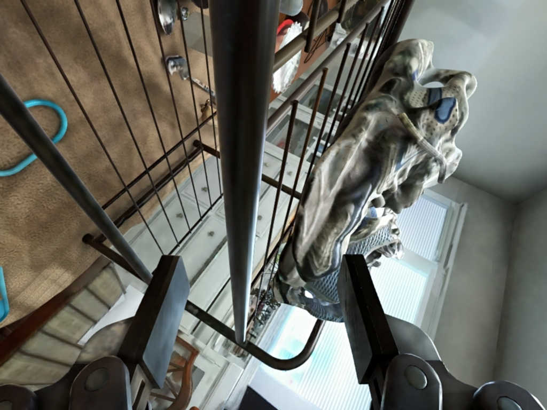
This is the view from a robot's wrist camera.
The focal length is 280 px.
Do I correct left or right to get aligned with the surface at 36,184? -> left
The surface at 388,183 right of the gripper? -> Yes.
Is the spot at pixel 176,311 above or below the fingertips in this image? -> Below.
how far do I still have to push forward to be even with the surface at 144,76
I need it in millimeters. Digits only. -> 352
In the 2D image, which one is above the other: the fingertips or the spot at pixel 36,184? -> The spot at pixel 36,184.
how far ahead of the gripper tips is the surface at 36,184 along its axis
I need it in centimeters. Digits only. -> 21.6
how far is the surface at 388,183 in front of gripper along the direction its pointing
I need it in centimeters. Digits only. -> 9.3
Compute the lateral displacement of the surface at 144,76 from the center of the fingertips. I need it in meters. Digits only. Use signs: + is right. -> -0.181
